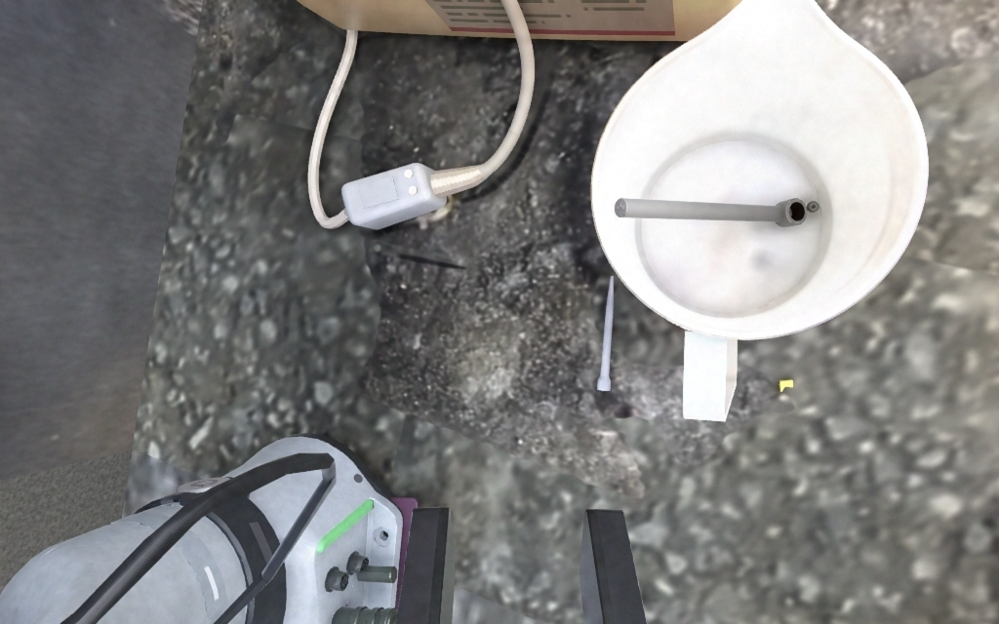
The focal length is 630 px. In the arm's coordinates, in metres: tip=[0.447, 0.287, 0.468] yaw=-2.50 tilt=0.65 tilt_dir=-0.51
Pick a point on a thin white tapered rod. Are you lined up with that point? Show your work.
Thin white tapered rod: pixel (604, 382)
Where the gripper would land if lowered straight down: (650, 364)
Gap right in the picture ≈ -0.034 m
Gap up in the picture ≈ -0.013 m
Picture right, in the arm's axes = (cos(yaw), sin(yaw)) = (cos(-2.50), sin(-2.50)) = (-0.801, -0.598)
Picture up, in the arm's axes = (-sin(yaw), cos(yaw)) = (0.598, -0.801)
Move = gap right × picture right + gap up × picture up = -0.034 × (-0.801, -0.598) + (-0.013) × (0.598, -0.801) = (0.019, 0.031) m
Goal = tip + move = (0.447, 0.287) + (0.019, 0.031) = (0.466, 0.318) m
Length of the move = √(0.019² + 0.031²) = 0.036 m
Lined up (within 0.02 m)? 0.036 ≥ 0.02, so no
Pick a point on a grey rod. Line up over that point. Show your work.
Grey rod: pixel (688, 210)
Where the gripper would land if lowered straight down: (650, 364)
Gap right in the picture ≈ 0.029 m
Gap up in the picture ≈ 0.097 m
Picture right, in the arm's axes = (cos(yaw), sin(yaw)) = (cos(-2.50), sin(-2.50)) = (-0.801, -0.598)
Picture up, in the arm's axes = (-sin(yaw), cos(yaw)) = (0.598, -0.801)
Move = gap right × picture right + gap up × picture up = 0.029 × (-0.801, -0.598) + 0.097 × (0.598, -0.801) = (0.035, -0.095) m
Goal = tip + move = (0.447, 0.287) + (0.035, -0.095) = (0.482, 0.192) m
Length of the move = √(0.035² + (-0.095)²) = 0.101 m
Lined up before moving (within 0.02 m)? 0.101 ≥ 0.02, so no
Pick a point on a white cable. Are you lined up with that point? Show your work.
White cable: pixel (413, 182)
Where the gripper would land if lowered straight down: (650, 364)
Gap right in the picture ≈ -0.175 m
Gap up in the picture ≈ 0.141 m
Picture right, in the arm's axes = (cos(yaw), sin(yaw)) = (cos(-2.50), sin(-2.50)) = (-0.801, -0.598)
Picture up, in the arm's axes = (-sin(yaw), cos(yaw)) = (0.598, -0.801)
Move = gap right × picture right + gap up × picture up = -0.175 × (-0.801, -0.598) + 0.141 × (0.598, -0.801) = (0.224, -0.008) m
Goal = tip + move = (0.447, 0.287) + (0.224, -0.008) = (0.671, 0.279) m
Length of the move = √(0.224² + (-0.008)²) = 0.224 m
Lined up (within 0.02 m)? 0.224 ≥ 0.02, so no
